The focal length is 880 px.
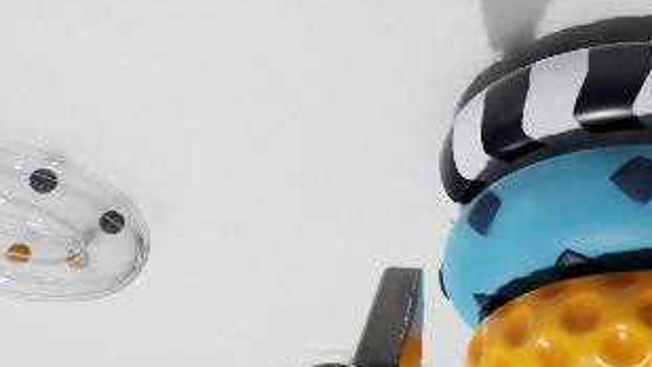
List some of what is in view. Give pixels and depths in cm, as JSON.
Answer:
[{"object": "yellow orange ring", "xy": [627, 313], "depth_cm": 16.2}]

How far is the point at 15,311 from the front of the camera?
1.344 feet

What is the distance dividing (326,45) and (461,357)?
218 millimetres

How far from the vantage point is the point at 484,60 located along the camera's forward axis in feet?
0.678

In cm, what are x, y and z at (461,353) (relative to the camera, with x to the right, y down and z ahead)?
(6.0, 7.5, 38.6)

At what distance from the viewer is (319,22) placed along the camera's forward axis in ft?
0.673

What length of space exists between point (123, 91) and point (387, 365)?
14.4cm

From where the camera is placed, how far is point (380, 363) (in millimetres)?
124

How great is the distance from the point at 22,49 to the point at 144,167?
5.7cm

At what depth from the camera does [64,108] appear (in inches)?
10.11

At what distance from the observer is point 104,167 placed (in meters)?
0.284

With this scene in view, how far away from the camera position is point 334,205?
0.283 metres

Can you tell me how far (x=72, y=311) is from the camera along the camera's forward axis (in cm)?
40.1

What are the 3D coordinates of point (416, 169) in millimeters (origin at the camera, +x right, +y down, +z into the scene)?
(27, -4, 256)
